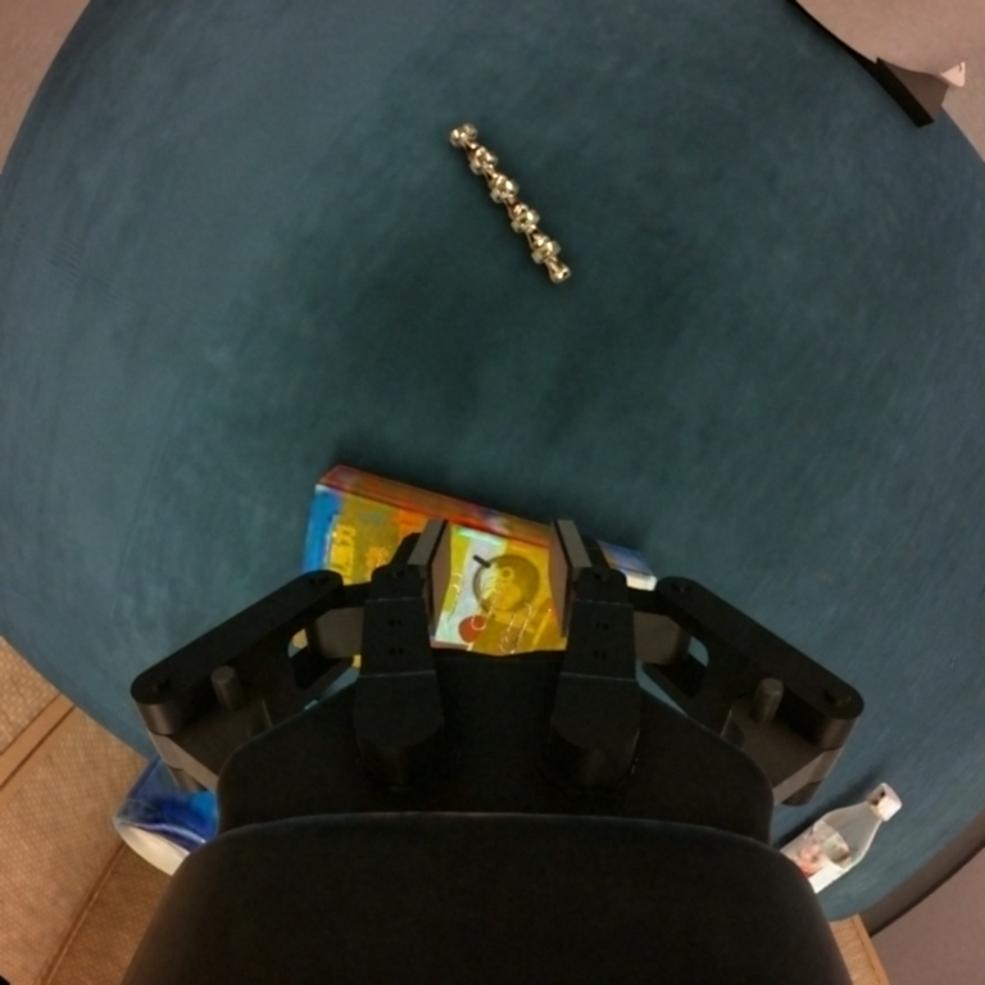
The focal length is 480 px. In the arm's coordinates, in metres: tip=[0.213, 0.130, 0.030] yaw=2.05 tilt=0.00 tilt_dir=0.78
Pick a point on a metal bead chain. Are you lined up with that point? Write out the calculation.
Metal bead chain: at (466, 139)
Spot straight below the gripper: (500, 491)
Gap right in the picture ≈ -0.016 m
Gap up in the picture ≈ 0.155 m
Picture right, in the arm's axes = (cos(yaw), sin(yaw)) = (cos(2.05), sin(2.05)) = (-0.461, 0.887)
Picture up, in the arm's axes = (-sin(yaw), cos(yaw)) = (-0.887, -0.461)
Move = gap right × picture right + gap up × picture up = -0.016 × (-0.461, 0.887) + 0.155 × (-0.887, -0.461) = (-0.130, -0.086) m
Target = tip + move = (0.213, 0.130) + (-0.130, -0.086) = (0.083, 0.044) m
Distance to move = √((-0.130)² + (-0.086)²) = 0.156 m
Lined up (within 0.02 m)? 0.156 ≥ 0.02, so no
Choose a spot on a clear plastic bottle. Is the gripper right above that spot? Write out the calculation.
Clear plastic bottle: at (853, 822)
Spot straight below the gripper: (500, 491)
Gap right in the picture ≈ 0.316 m
Gap up in the picture ≈ -0.287 m
Picture right, in the arm's axes = (cos(yaw), sin(yaw)) = (cos(2.05), sin(2.05)) = (-0.461, 0.887)
Picture up, in the arm's axes = (-sin(yaw), cos(yaw)) = (-0.887, -0.461)
Move = gap right × picture right + gap up × picture up = 0.316 × (-0.461, 0.887) + (-0.287) × (-0.887, -0.461) = (0.109, 0.413) m
Target = tip + move = (0.213, 0.130) + (0.109, 0.413) = (0.322, 0.543) m
Distance to move = √(0.109² + 0.413²) = 0.427 m
Lined up (within 0.02 m)? 0.427 ≥ 0.02, so no
